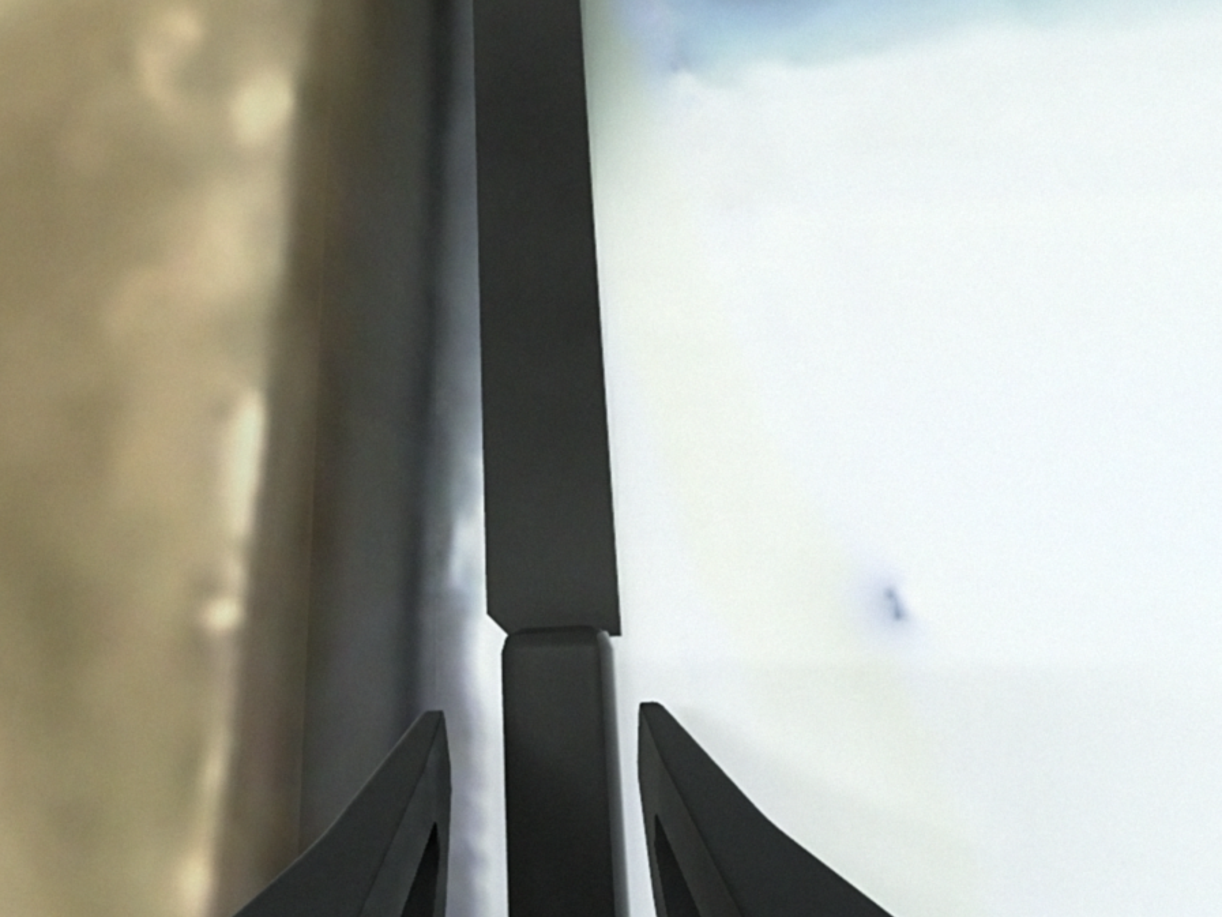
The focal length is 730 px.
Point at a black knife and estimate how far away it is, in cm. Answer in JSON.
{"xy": [522, 299], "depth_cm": 14.3}
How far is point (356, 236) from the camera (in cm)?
12.4
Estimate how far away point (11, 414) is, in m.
0.127
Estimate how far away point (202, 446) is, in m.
0.112
